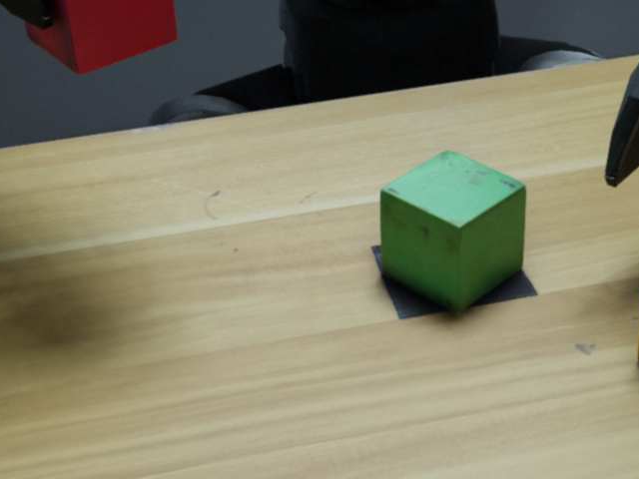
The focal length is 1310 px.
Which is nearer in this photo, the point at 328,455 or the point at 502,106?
the point at 328,455

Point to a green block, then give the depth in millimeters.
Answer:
[465,243], 474 millimeters

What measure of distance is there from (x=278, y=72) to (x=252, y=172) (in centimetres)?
27.4

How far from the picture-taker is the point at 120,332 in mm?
490

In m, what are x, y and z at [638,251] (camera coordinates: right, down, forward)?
(0.126, 0.005, 0.517)

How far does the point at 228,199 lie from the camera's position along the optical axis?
22.15 inches

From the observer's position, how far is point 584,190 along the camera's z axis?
55.5cm

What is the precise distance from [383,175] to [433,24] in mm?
255

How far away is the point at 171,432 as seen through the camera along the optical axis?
444 mm

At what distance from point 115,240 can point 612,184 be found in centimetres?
20.4

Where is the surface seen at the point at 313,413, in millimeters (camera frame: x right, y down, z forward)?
(-2, 60, 448)

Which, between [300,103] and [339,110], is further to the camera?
[300,103]

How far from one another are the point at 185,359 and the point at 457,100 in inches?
8.59

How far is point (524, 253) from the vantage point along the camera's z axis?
0.519 metres

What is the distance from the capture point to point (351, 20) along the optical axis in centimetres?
79.7

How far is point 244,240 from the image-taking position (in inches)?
21.10

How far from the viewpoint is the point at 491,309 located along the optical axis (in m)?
0.491

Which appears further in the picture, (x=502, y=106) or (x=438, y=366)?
(x=502, y=106)
